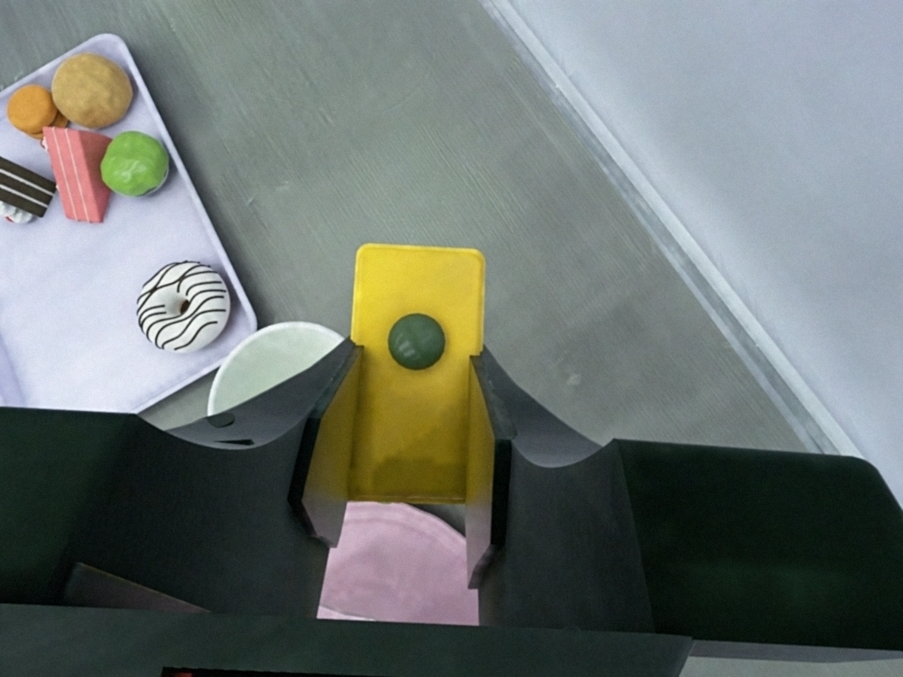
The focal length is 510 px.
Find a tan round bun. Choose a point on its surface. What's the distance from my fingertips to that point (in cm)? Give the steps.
Where the fingertips would meet: pixel (419, 334), depth ≈ 14.5 cm
Tan round bun: pixel (91, 87), depth ≈ 39.7 cm
Ahead = object depth - fingertip depth = 39.7 - 14.5 = 25.2 cm
Right of the fingertips ≈ -27.2 cm
Down from the fingertips ≈ -19.5 cm
Total distance = √(ahead² + right² + down²) = √(25.2² + (-27.2)² + (-19.5)²) = 41.9 cm
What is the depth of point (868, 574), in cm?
3.3
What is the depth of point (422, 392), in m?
0.133
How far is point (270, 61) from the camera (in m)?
0.418
